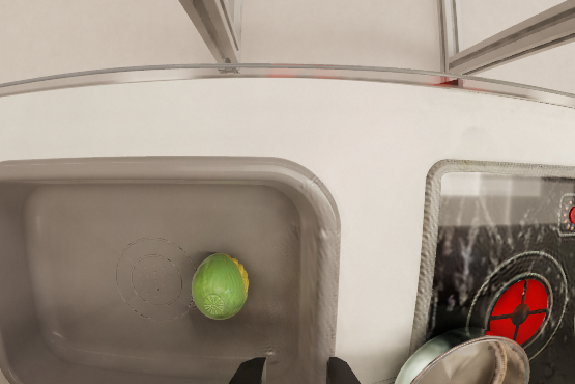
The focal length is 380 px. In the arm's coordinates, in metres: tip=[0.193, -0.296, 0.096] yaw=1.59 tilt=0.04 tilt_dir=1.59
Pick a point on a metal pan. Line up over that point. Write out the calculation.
Metal pan: pixel (452, 382)
Going straight down, the gripper lands at: (286, 302)
Gap right in the image ≈ 0.110 m
Gap up in the image ≈ -0.045 m
Image right, in the arm's axes = (cos(yaw), sin(yaw)) = (cos(1.59), sin(1.59)) = (-0.019, 1.000)
Image up, in the arm's axes = (-sin(yaw), cos(yaw)) = (-1.000, -0.019)
Move = gap right × image right + gap up × image up = 0.110 × (-0.019, 1.000) + (-0.045) × (-1.000, -0.019) = (0.043, 0.111) m
New position = tip + move = (0.193, -0.296) + (0.043, 0.111) = (0.236, -0.185) m
Length of the move = √(0.043² + 0.111²) = 0.119 m
Lined up before the move (within 0.02 m)? 0.119 ≥ 0.02, so no
